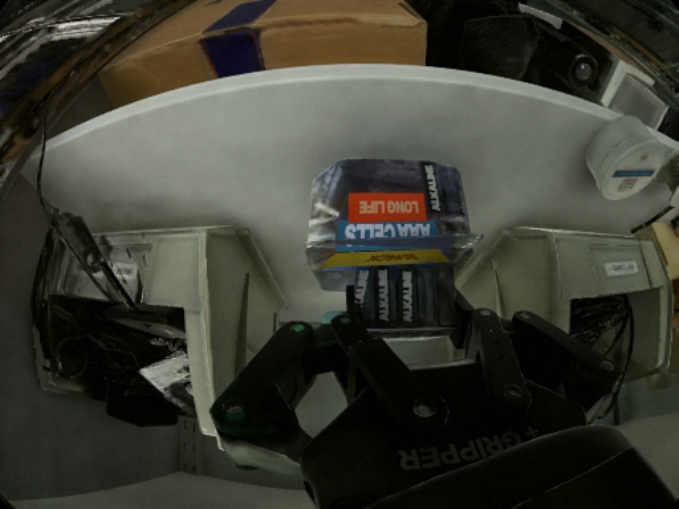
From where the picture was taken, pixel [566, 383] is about 7 centimetres away.
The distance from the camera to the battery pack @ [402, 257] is 12 centimetres.
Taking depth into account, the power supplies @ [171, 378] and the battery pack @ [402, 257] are 19 centimetres apart.
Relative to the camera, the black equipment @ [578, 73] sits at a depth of 27 centimetres.
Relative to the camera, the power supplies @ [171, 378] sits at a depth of 18 centimetres.
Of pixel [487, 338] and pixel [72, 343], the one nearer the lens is pixel [487, 338].
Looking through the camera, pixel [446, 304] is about 13 centimetres away.
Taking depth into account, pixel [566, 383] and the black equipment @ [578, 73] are 48 centimetres apart.
